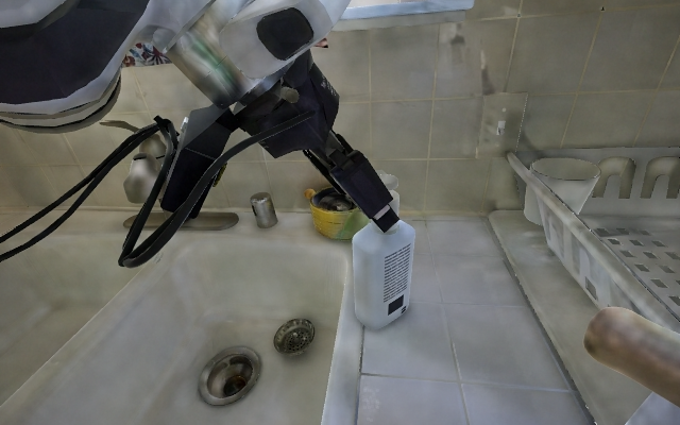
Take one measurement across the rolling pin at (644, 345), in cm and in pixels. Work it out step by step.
True size ≈ 2.1 cm
Endpoints: (627, 377), (657, 324)
Size in the image = √((657 − 627)² + (377 − 324)²) = 61 px
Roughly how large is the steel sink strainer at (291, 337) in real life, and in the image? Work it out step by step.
True size ≈ 7.8 cm
Endpoints: (274, 337), (313, 337)
Size in the image = 313 − 274 = 39 px
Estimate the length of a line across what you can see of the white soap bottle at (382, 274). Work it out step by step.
True size ≈ 7.4 cm
Endpoints: (354, 274), (411, 274)
Size in the image = 411 − 354 = 57 px
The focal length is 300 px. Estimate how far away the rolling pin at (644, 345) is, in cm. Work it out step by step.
Distance from the camera = focal length × true size ÷ size in the image = 300 × 2.1 ÷ 61 = 10.3 cm
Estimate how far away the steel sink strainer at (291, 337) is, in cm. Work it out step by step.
Distance from the camera = focal length × true size ÷ size in the image = 300 × 7.8 ÷ 39 = 60.0 cm
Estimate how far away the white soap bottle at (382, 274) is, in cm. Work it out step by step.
Distance from the camera = focal length × true size ÷ size in the image = 300 × 7.4 ÷ 57 = 38.9 cm
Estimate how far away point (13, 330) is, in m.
0.674
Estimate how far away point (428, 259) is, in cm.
51.2
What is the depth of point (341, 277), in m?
0.581
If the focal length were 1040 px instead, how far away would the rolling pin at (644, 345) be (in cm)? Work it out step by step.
Distance from the camera = focal length × true size ÷ size in the image = 1040 × 2.1 ÷ 61 = 35.8 cm
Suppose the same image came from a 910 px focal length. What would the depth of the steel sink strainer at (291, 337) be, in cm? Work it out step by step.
Distance from the camera = focal length × true size ÷ size in the image = 910 × 7.8 ÷ 39 = 182.0 cm
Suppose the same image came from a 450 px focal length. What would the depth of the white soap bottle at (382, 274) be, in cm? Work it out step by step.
Distance from the camera = focal length × true size ÷ size in the image = 450 × 7.4 ÷ 57 = 58.4 cm
